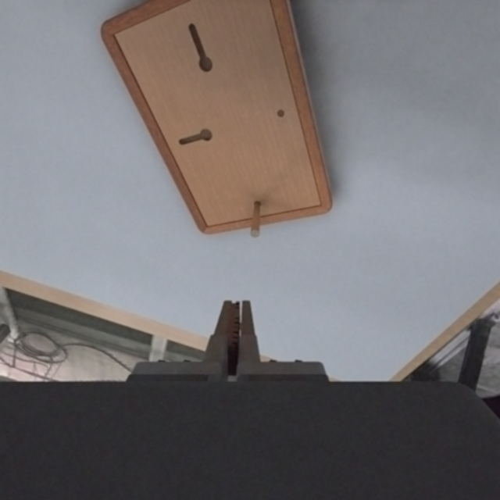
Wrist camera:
Relative to the gripper's current aim, how far over and up or down is the point at (x=183, y=158)? [centimetres] Digits only. Count right and up as positive.
[-4.5, +6.9]

In which direction and by how much should the end effector translate sideways to align with the point at (x=48, y=102)? [centimetres] Digits only. Use signs: + is right.
-15.9

Horizontal and vertical move so the jaws point at the point at (x=393, y=197)? [centimetres] Digits only. Positive means right and up.
[+12.3, +3.9]

Check the wrist cam and decide if the hand goes up or down to aim at the point at (x=48, y=102).
up

